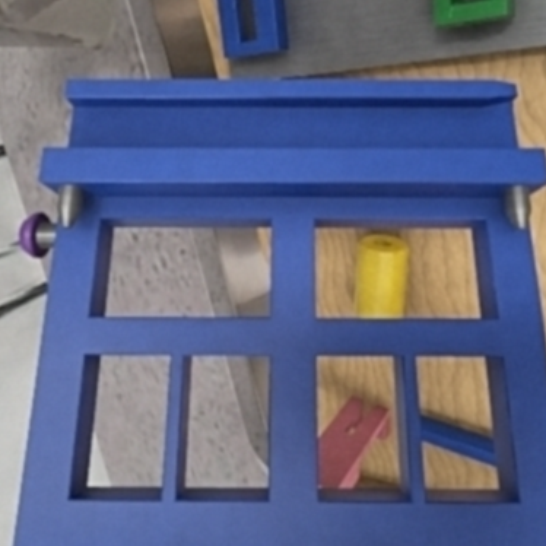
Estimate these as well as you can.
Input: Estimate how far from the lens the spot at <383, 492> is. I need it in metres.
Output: About 0.110 m.
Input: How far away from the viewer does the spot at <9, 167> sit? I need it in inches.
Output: Looks like 15.5 in.
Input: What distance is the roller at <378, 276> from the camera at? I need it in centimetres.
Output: About 21.9 cm.
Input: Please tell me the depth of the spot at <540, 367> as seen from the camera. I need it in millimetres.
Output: The depth is 106 mm.
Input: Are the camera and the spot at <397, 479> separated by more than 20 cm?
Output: Yes
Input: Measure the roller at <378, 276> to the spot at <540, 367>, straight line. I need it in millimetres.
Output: The distance is about 114 mm.
